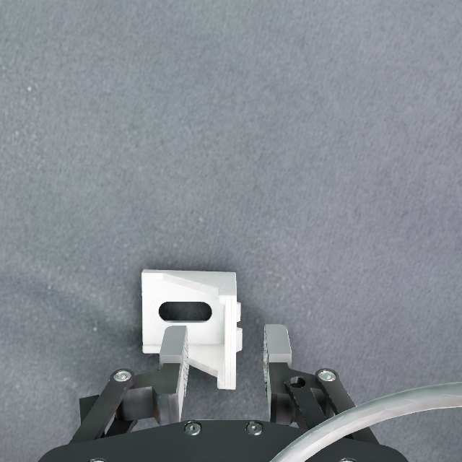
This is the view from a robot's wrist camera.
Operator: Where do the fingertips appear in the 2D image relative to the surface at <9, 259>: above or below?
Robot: below
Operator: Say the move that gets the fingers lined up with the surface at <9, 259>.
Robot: left: 3.6 inches; up: 0.7 inches
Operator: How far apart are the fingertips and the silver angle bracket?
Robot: 1.2 inches
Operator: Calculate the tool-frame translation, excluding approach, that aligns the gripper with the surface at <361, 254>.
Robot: right: 2.2 inches; up: 0.8 inches
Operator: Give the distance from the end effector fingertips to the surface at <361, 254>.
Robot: 2.9 inches
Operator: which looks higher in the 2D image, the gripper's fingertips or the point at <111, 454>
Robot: the gripper's fingertips
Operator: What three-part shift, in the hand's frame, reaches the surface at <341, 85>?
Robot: right: 1.8 inches; up: 3.4 inches; forward: 2.3 inches
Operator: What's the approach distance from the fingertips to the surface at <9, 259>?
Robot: 1.6 inches
